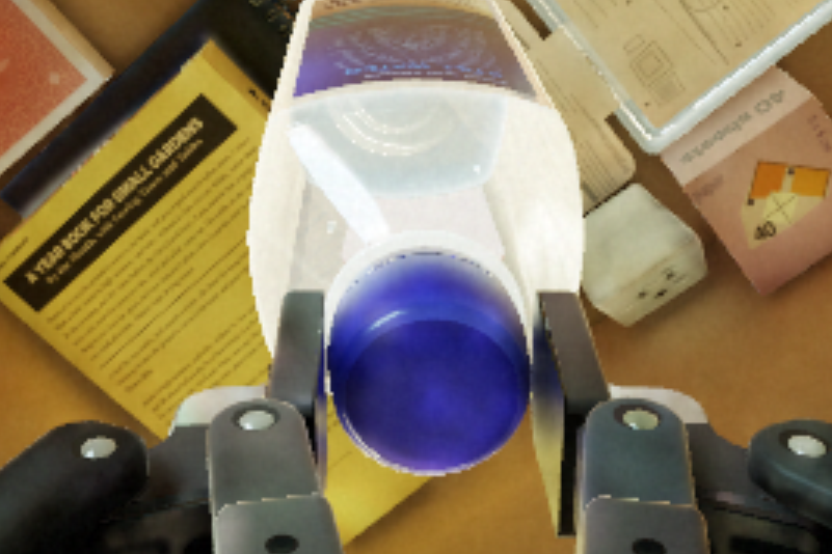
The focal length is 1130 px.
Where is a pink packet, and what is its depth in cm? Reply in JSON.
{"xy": [733, 172], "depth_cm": 44.0}
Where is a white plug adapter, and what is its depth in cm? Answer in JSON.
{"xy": [640, 231], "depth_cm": 46.6}
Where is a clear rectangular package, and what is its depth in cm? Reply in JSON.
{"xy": [665, 54], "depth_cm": 46.6}
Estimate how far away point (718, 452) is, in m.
0.139
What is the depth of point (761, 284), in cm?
45.8
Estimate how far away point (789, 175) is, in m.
0.441
